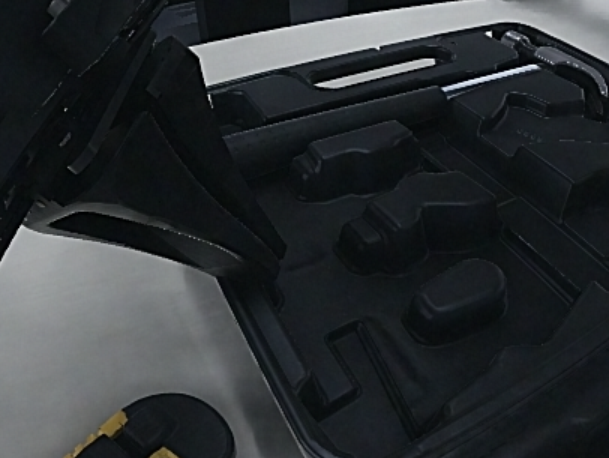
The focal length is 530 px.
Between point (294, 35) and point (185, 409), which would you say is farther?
point (294, 35)

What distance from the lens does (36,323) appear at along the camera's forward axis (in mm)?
189

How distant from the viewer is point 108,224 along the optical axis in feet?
0.471

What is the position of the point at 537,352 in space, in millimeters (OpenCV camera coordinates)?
(67, 36, 141)

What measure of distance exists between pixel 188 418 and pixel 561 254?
15.2cm

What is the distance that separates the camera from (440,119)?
27.6 centimetres

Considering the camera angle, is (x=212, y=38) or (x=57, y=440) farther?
(x=212, y=38)

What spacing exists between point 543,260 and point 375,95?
0.127 meters

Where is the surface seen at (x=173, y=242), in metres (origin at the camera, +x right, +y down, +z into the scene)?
(-0.039, 0.004, 0.154)

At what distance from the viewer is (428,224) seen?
19.8cm

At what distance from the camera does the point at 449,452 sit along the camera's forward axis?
0.402 feet

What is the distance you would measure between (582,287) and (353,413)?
100 mm

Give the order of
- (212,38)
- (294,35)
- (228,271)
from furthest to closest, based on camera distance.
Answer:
1. (212,38)
2. (294,35)
3. (228,271)

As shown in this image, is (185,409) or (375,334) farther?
(375,334)

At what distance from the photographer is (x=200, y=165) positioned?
134 millimetres

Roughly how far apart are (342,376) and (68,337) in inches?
4.07

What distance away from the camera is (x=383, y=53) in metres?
0.298

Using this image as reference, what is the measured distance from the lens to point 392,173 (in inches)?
9.12

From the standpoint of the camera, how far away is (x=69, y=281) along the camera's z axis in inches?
8.13

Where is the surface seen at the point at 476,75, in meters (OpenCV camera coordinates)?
(0.098, -0.085, 0.280)

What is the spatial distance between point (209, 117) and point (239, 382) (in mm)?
87

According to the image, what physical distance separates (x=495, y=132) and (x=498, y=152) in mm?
16

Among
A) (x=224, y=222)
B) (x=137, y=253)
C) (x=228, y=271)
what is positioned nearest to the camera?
(x=224, y=222)
